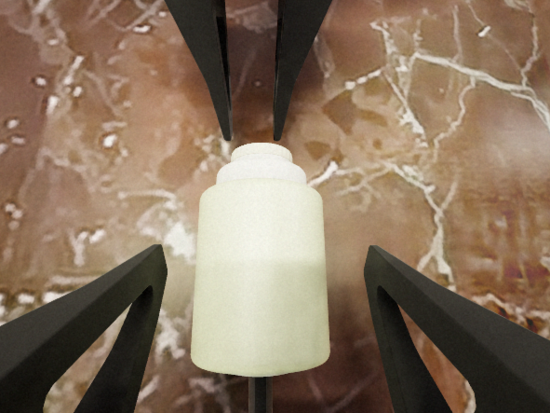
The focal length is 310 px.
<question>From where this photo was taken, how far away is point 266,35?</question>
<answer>8.6 inches.</answer>
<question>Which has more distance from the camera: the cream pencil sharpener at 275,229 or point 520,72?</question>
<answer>Point 520,72.</answer>
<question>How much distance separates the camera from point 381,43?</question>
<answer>8.7 inches.</answer>
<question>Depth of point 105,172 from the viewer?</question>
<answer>7.4 inches.</answer>
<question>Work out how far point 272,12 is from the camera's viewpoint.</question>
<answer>8.9 inches.</answer>
